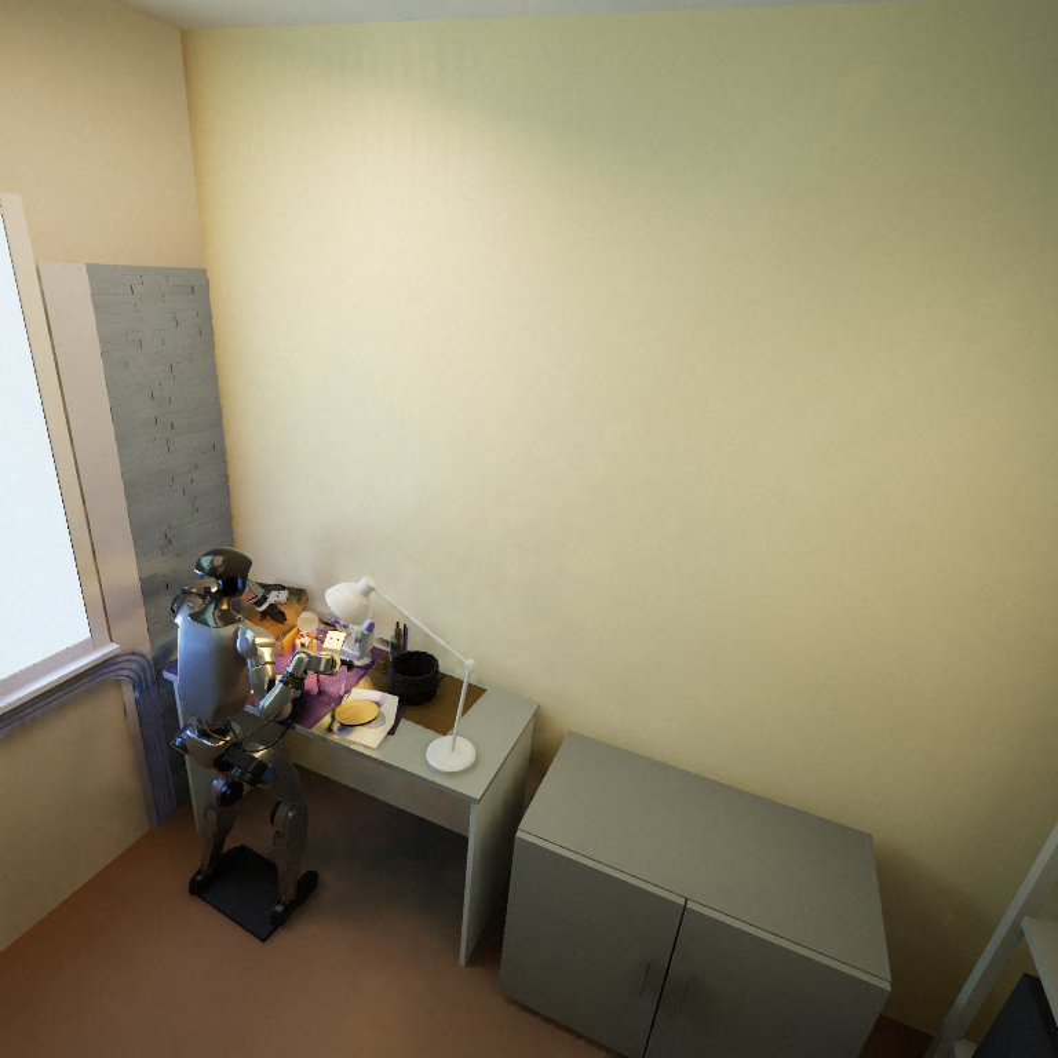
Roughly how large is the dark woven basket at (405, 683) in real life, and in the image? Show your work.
Real size ≈ 18.7 cm
Edges: (413, 650), (413, 704)
Size in the image = 704 - 650 = 54 px
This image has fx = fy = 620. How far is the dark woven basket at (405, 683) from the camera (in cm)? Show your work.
Depth = focal length × real size / size in the image = 620 × 18.7 / 54 = 214.7 cm
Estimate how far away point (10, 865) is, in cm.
186.1
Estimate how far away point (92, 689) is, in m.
1.983
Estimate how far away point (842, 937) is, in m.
1.447
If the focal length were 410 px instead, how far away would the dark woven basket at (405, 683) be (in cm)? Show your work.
Depth = focal length × real size / size in the image = 410 × 18.7 / 54 = 142.0 cm
